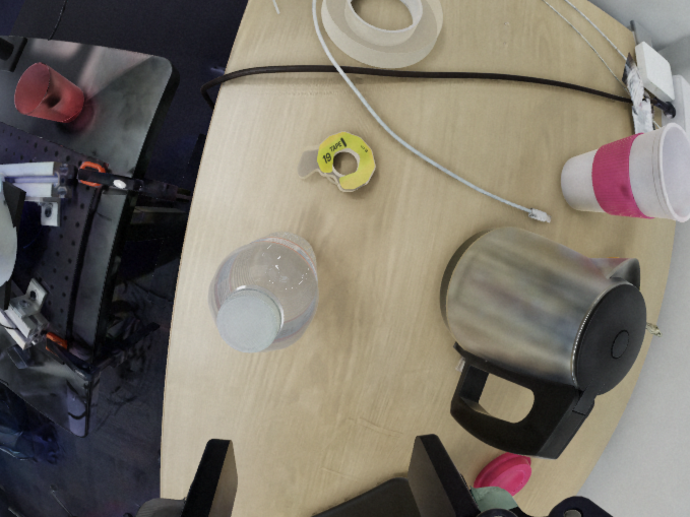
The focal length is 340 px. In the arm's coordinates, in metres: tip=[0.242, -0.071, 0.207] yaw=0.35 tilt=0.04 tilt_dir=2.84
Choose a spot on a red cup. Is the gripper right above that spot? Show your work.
Red cup: at (52, 99)
Going straight down, the gripper lands at: (316, 291)
Offset right in the image ≈ -0.314 m
Offset up in the image ≈ 0.219 m
Image right, in the arm's axes = (cos(yaw), sin(yaw)) = (cos(0.35), sin(0.35)) = (0.939, 0.343)
Image up, in the arm's axes = (-sin(yaw), cos(yaw)) = (-0.343, 0.939)
Move = offset right × image right + offset up × image up = -0.314 × (0.939, 0.343) + 0.219 × (-0.343, 0.939) = (-0.370, 0.098) m
Target = tip + move = (0.242, -0.071) + (-0.370, 0.098) = (-0.128, 0.027) m
Distance to move = √((-0.370)² + 0.098²) = 0.383 m
Lined up (within 0.02 m)? 0.383 ≥ 0.02, so no
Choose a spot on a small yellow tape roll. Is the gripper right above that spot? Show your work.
Small yellow tape roll: at (314, 158)
Going straight down, the gripper lands at: (316, 291)
Offset right in the image ≈ -0.002 m
Offset up in the image ≈ 0.129 m
Image right, in the arm's axes = (cos(yaw), sin(yaw)) = (cos(0.35), sin(0.35)) = (0.939, 0.343)
Image up, in the arm's axes = (-sin(yaw), cos(yaw)) = (-0.343, 0.939)
Move = offset right × image right + offset up × image up = -0.002 × (0.939, 0.343) + 0.129 × (-0.343, 0.939) = (-0.046, 0.120) m
Target = tip + move = (0.242, -0.071) + (-0.046, 0.120) = (0.196, 0.049) m
Distance to move = √((-0.046)² + 0.120²) = 0.129 m
Lined up (within 0.02 m)? 0.129 ≥ 0.02, so no
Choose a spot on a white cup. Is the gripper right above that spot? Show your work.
White cup: at (660, 155)
Going straight down, the gripper lands at: (316, 291)
Offset right in the image ≈ 0.286 m
Offset up in the image ≈ 0.127 m
Image right, in the arm's axes = (cos(yaw), sin(yaw)) = (cos(0.35), sin(0.35)) = (0.939, 0.343)
Image up, in the arm's axes = (-sin(yaw), cos(yaw)) = (-0.343, 0.939)
Move = offset right × image right + offset up × image up = 0.286 × (0.939, 0.343) + 0.127 × (-0.343, 0.939) = (0.225, 0.217) m
Target = tip + move = (0.242, -0.071) + (0.225, 0.217) = (0.467, 0.146) m
Distance to move = √(0.225² + 0.217²) = 0.313 m
Lined up (within 0.02 m)? 0.313 ≥ 0.02, so no
